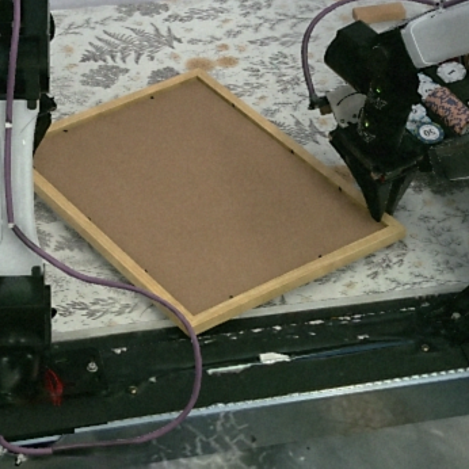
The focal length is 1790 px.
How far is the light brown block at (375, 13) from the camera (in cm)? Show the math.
Actual span ≈ 8.0 cm
Opposite edges: (352, 16), (405, 10)
Apparent span = sqrt((405 - 352)^2 + (16 - 10)^2) = 53 px
Depth = focal length * actual span / apparent span = 1790 * 8.0 / 53 = 270.2 cm
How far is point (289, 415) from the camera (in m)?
2.02
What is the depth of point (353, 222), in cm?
226.7
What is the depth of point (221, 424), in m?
2.00
